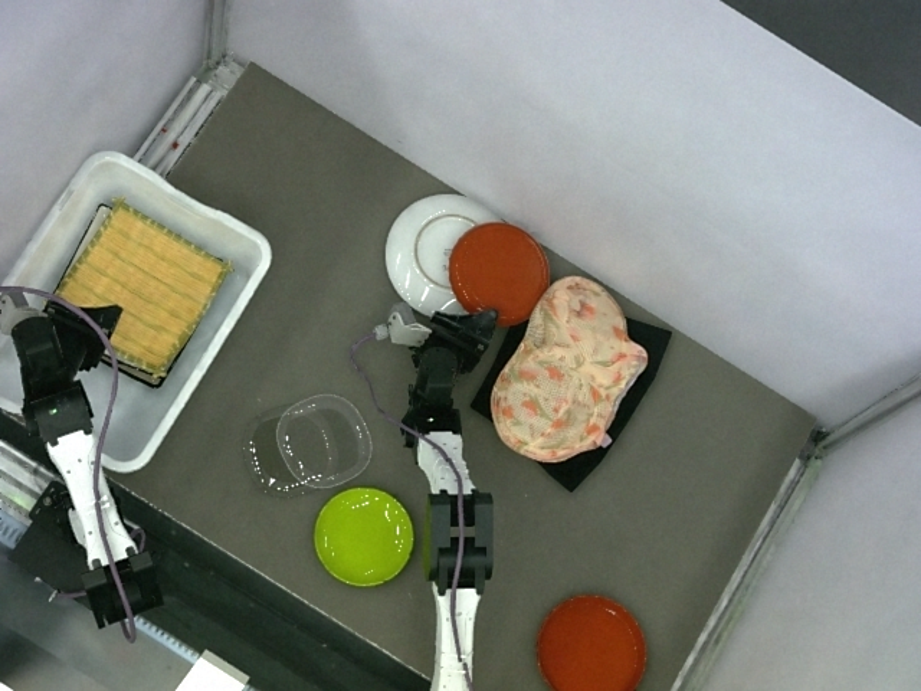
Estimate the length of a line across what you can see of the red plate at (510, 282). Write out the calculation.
True size: about 16.7 cm
Edges: (452, 249), (543, 295)
Apparent size = sqrt((543 - 452)^2 + (295 - 249)^2) = 102 px
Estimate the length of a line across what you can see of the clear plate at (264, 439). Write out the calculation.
True size: about 14.1 cm
Edges: (262, 411), (287, 497)
Apparent size = sqrt((287 - 262)^2 + (497 - 411)^2) = 90 px
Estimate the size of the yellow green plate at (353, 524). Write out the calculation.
True size: about 15.4 cm
Edges: (313, 536), (413, 536)
Apparent size = 413 - 313 = 100 px
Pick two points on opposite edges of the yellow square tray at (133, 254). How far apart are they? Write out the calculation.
True size: about 21.2 cm
Edges: (84, 249), (198, 323)
Apparent size = sqrt((198 - 84)^2 + (323 - 249)^2) = 136 px
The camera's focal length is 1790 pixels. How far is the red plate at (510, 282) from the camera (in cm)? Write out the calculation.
Depth = focal length * true size / apparent size = 1790 * 16.7 / 102 = 293.1 cm
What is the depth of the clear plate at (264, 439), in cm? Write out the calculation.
Depth = focal length * true size / apparent size = 1790 * 14.1 / 90 = 280.4 cm
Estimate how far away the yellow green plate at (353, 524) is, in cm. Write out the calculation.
Depth = focal length * true size / apparent size = 1790 * 15.4 / 100 = 275.7 cm
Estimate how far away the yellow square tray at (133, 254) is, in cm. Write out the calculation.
Depth = focal length * true size / apparent size = 1790 * 21.2 / 136 = 279.0 cm
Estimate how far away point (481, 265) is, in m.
2.870
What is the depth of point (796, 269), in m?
2.542
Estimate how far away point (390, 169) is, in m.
2.943
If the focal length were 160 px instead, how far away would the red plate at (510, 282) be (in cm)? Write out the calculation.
Depth = focal length * true size / apparent size = 160 * 16.7 / 102 = 26.2 cm
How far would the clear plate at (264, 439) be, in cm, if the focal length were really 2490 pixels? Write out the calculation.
Depth = focal length * true size / apparent size = 2490 * 14.1 / 90 = 390.1 cm
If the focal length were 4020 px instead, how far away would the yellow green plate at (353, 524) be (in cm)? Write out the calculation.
Depth = focal length * true size / apparent size = 4020 * 15.4 / 100 = 619.1 cm
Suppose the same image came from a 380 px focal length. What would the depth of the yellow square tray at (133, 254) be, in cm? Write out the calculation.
Depth = focal length * true size / apparent size = 380 * 21.2 / 136 = 59.2 cm
